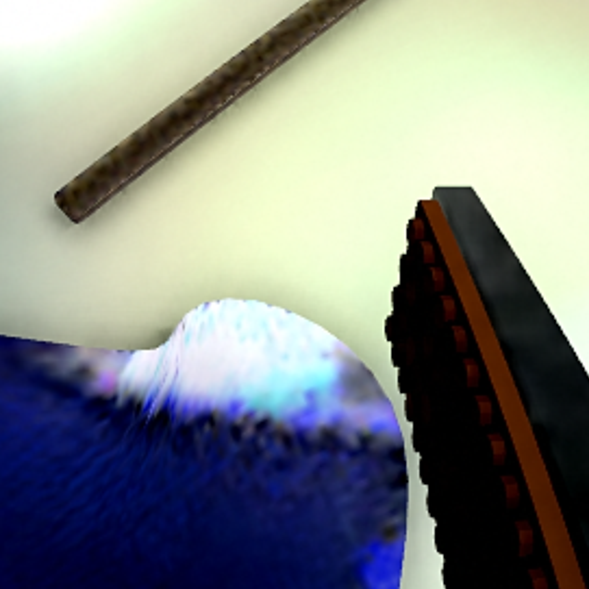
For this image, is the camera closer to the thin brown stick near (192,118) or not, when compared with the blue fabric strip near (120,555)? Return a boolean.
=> false
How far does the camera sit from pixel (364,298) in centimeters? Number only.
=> 17.2
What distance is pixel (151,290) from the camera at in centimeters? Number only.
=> 16.7
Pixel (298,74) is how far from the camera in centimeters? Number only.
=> 18.5
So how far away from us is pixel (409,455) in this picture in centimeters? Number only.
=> 16.3
